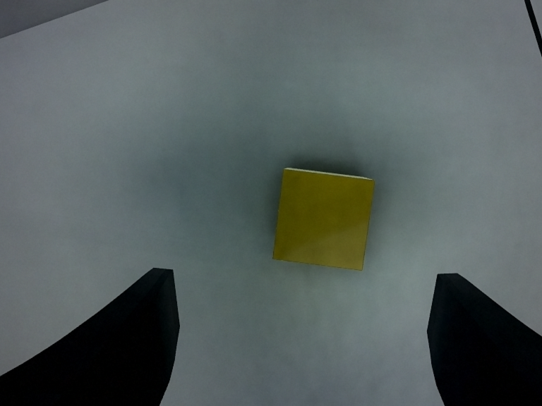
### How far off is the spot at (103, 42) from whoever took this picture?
roughly 23.2 cm

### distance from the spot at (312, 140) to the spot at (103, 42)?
roughly 12.0 cm

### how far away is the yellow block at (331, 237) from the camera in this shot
roughly 19.1 cm

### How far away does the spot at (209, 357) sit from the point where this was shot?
roughly 24.4 cm

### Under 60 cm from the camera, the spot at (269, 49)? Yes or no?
yes

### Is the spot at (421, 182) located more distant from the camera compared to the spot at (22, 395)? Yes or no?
yes

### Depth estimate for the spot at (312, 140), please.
roughly 22.8 cm

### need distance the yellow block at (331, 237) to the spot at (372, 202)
roughly 4.8 cm

